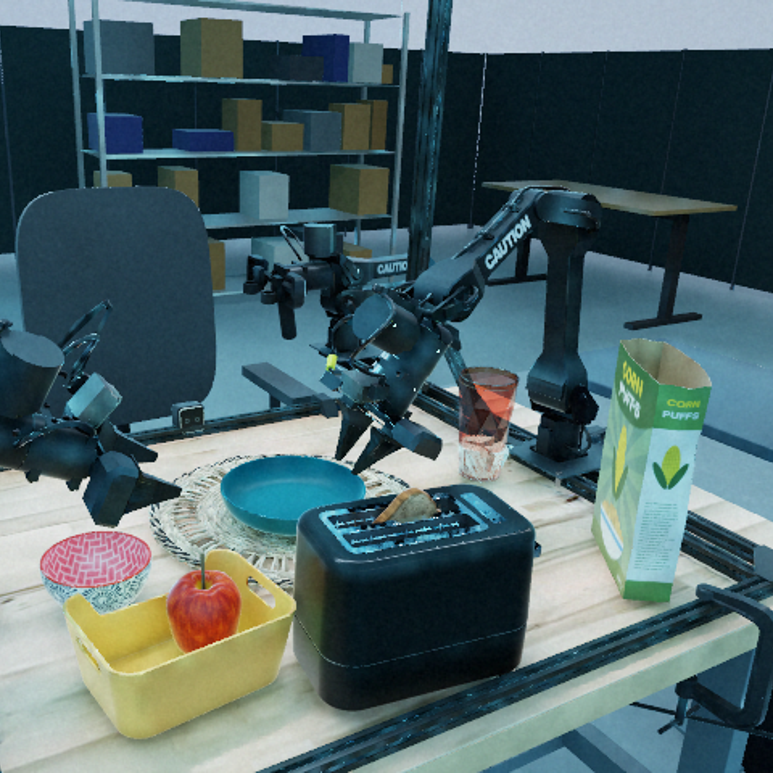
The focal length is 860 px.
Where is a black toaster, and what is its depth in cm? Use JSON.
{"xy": [422, 635], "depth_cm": 79.3}
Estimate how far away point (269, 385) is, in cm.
200.0
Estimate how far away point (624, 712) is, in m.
2.000
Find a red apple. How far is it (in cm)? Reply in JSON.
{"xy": [194, 625], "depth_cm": 83.0}
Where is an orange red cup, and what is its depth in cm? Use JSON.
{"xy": [493, 392], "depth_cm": 122.7}
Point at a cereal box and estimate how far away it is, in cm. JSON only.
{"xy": [632, 469], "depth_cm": 98.3}
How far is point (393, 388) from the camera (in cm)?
106.4
